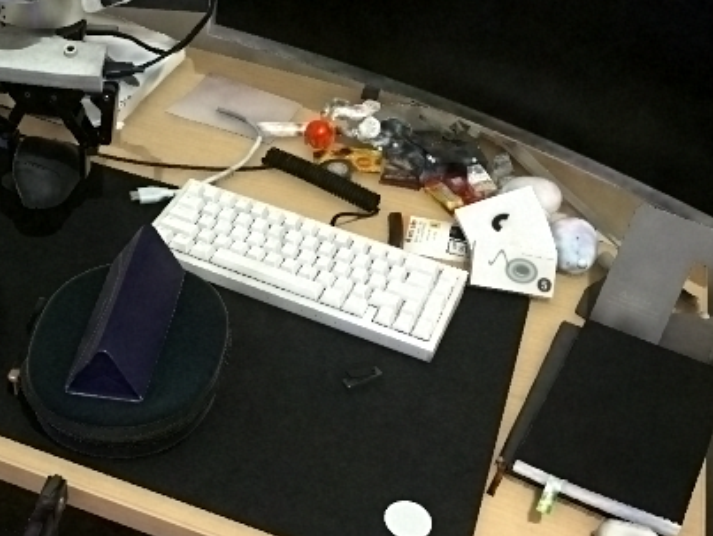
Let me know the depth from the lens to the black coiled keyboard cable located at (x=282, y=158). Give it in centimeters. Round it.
117 centimetres
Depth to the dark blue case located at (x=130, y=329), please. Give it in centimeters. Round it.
77 centimetres
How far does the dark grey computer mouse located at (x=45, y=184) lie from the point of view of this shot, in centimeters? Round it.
94 centimetres
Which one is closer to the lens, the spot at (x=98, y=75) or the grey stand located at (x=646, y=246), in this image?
the spot at (x=98, y=75)
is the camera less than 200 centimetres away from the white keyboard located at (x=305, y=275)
yes
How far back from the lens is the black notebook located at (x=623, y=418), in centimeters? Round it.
89 centimetres
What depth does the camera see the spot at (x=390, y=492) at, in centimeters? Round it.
82 centimetres
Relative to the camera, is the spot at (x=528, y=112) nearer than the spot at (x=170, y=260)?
no
